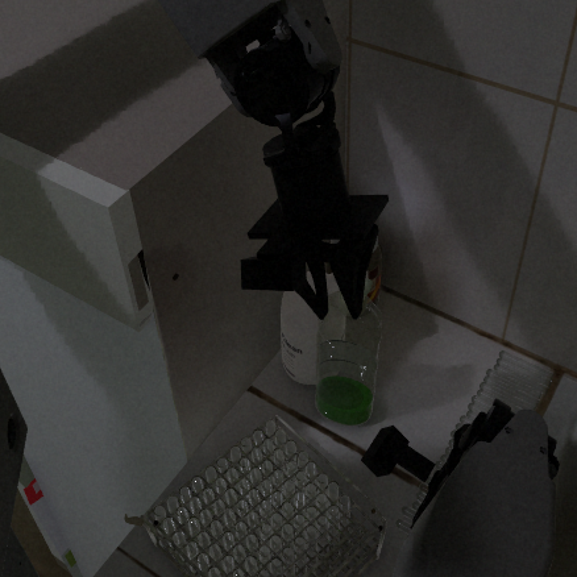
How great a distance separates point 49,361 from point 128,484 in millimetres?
246

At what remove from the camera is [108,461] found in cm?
118.9

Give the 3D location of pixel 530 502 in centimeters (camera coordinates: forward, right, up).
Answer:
(62.0, 18.1, -15.8)

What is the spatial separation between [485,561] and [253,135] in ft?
1.492

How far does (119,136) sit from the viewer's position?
73.3 cm

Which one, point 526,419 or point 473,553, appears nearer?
point 473,553

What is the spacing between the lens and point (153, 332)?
82.8 centimetres

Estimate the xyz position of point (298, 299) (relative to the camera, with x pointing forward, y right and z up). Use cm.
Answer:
(98.2, 1.2, -1.2)

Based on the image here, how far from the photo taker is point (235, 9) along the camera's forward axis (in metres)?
0.565

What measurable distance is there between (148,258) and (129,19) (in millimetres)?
303

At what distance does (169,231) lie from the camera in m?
0.761

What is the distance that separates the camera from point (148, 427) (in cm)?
100.9

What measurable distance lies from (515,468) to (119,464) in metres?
0.681

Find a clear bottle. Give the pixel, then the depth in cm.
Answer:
(341, 403), 98.6 cm

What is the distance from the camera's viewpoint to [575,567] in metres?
1.139

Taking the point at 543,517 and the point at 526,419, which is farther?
the point at 526,419

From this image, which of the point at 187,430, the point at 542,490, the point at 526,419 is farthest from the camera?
the point at 187,430

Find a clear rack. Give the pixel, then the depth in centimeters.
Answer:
(224, 521), 89.7 centimeters

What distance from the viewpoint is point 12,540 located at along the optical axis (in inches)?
33.49
